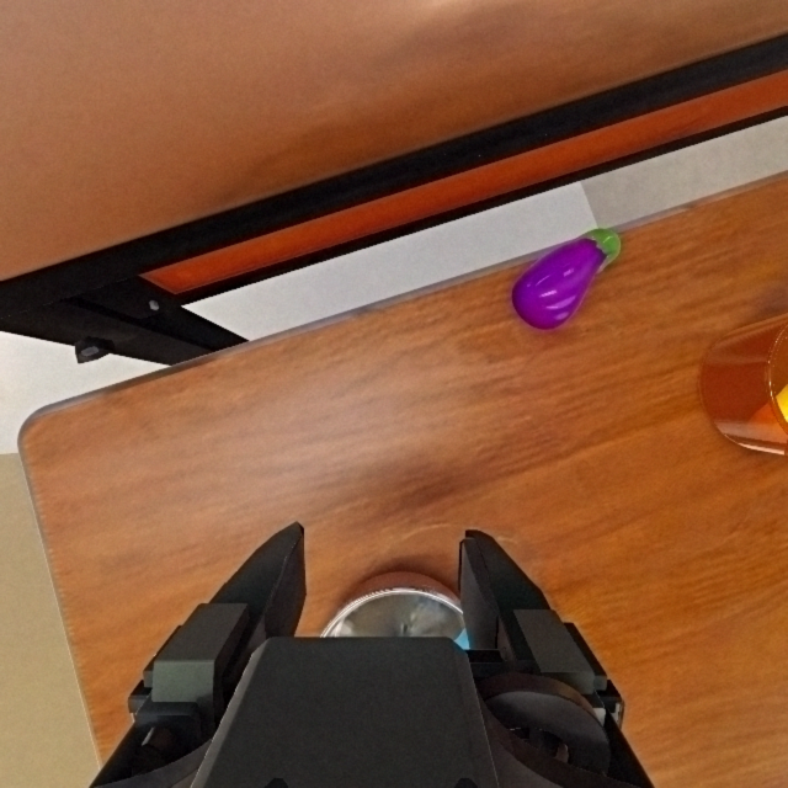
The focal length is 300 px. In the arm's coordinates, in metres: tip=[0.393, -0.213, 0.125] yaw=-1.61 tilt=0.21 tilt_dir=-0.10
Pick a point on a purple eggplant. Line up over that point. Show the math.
Purple eggplant: pixel (559, 275)
Spot straight below the gripper: (385, 495)
Gap right in the image ≈ 0.099 m
Gap up in the image ≈ 0.129 m
Image right, in the arm's axes = (cos(yaw), sin(yaw)) = (cos(-1.61), sin(-1.61)) = (-0.039, -0.999)
Image up, in the arm's axes = (-sin(yaw), cos(yaw)) = (0.999, -0.039)
Move = gap right * image right + gap up * image up = 0.099 * (-0.039, -0.999) + 0.129 * (0.999, -0.039) = (0.125, -0.104) m
Target = tip + move = (0.393, -0.213) + (0.125, -0.104) = (0.518, -0.317) m
Distance to move = sqrt(0.125^2 + (-0.104)^2) = 0.163 m
Lined up before the move (within 0.02 m)? 0.163 >= 0.02, so no
